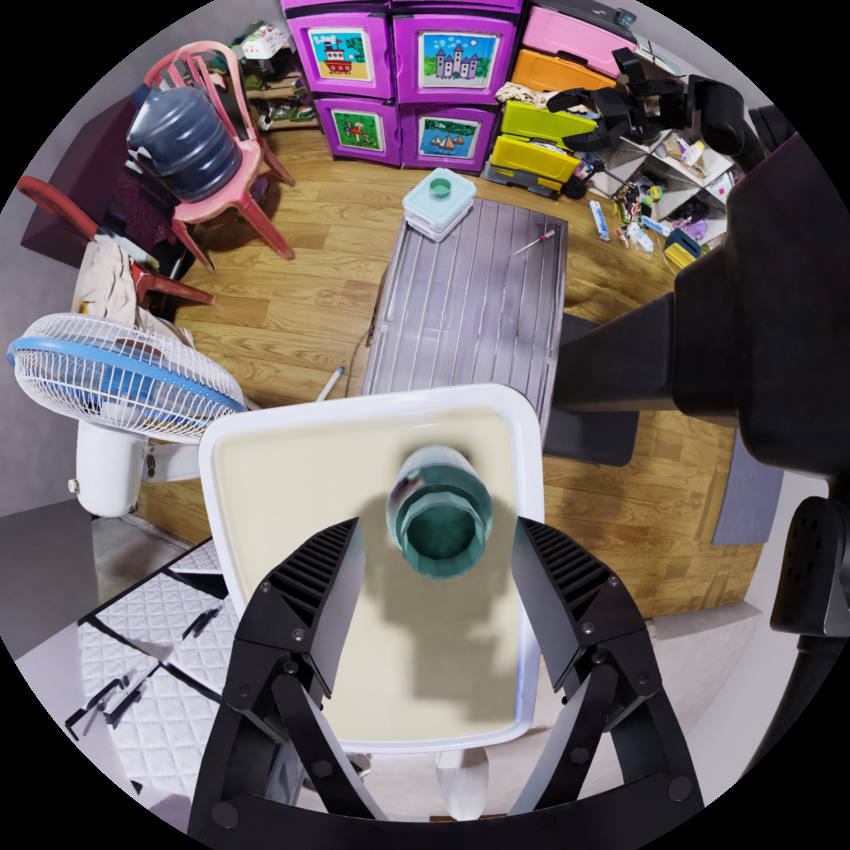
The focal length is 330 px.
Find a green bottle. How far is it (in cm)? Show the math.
Location: (445, 535)
Edge pixels: (394, 542), (483, 483)
Apparent size = √((483 − 394)² + (542 − 483)²) = 107 px
Actual size ≈ 5.0 cm
Distance from the camera = focal length × actual size ÷ apparent size = 330 × 5.0 ÷ 107 = 15.4 cm
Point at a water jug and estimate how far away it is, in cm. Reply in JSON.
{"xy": [205, 165], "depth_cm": 60.3}
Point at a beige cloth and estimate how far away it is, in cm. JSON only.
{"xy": [503, 92], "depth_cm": 64.1}
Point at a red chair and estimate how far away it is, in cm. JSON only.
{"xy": [174, 288], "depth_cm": 91.7}
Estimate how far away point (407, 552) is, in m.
0.127
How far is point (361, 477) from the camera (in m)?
0.232
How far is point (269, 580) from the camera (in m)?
0.085
